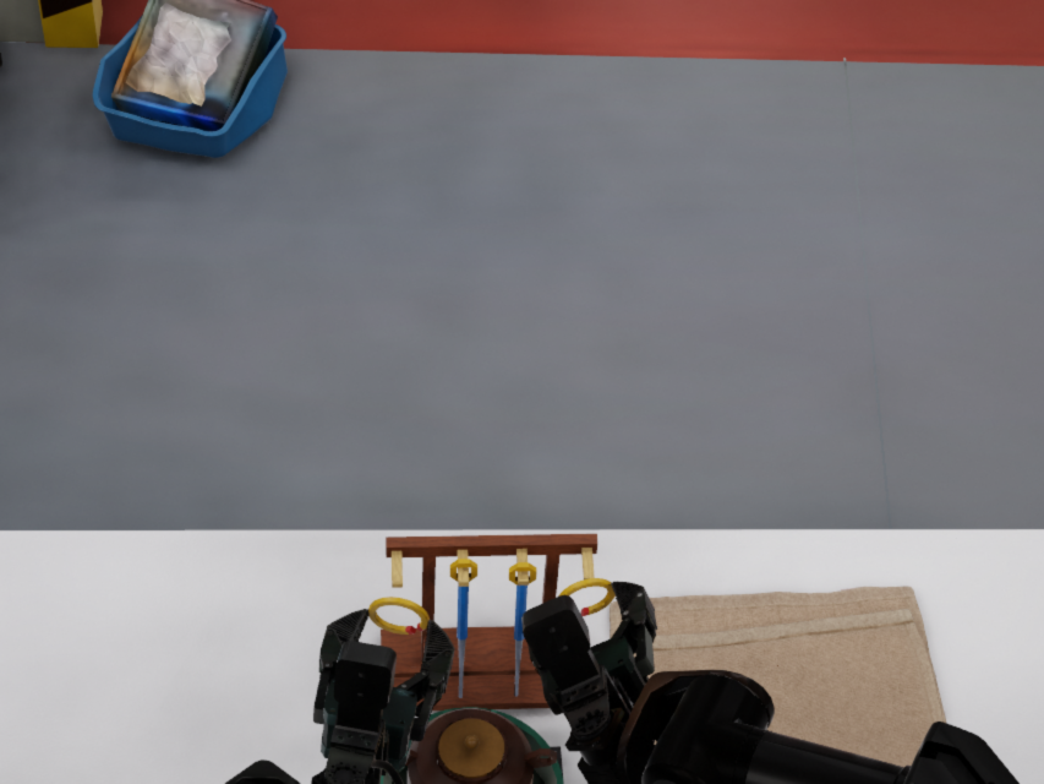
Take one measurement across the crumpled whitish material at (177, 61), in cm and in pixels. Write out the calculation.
Actual size ≈ 13.9 cm
Edges: (162, 95), (197, 17)
Size in pixels = √((197 − 162)² + (95 − 17)²) = 85 px
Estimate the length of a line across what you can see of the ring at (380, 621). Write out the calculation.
Actual size ≈ 5.6 cm
Edges: (368, 610), (428, 620)
Size in pixels = √((428 − 368)² + (620 − 610)²) = 61 px
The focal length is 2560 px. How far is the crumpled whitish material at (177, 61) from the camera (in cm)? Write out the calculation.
Depth = focal length × actual size ÷ size in pixels = 2560 × 13.9 ÷ 85 = 418.6 cm
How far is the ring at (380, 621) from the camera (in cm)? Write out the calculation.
Depth = focal length × actual size ÷ size in pixels = 2560 × 5.6 ÷ 61 = 235.0 cm
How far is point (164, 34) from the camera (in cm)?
404.7
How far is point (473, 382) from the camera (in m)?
3.81
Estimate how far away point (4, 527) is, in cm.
360.0
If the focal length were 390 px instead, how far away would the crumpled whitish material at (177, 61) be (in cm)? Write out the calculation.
Depth = focal length × actual size ÷ size in pixels = 390 × 13.9 ÷ 85 = 63.8 cm
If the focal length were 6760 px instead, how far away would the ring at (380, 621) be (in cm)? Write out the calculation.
Depth = focal length × actual size ÷ size in pixels = 6760 × 5.6 ÷ 61 = 620.6 cm
